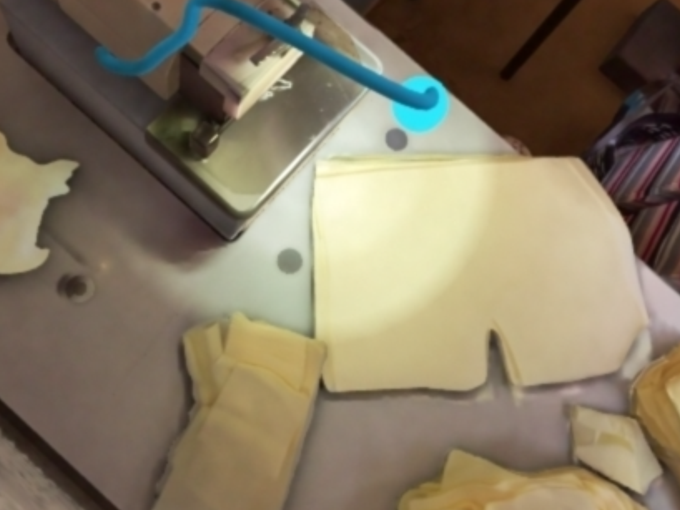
Edge to edge, the large fabric panel at pixel [562, 279] spans 9.3 in.
The large fabric panel at pixel [562, 279] lies at roughly 31.9 in from the camera.
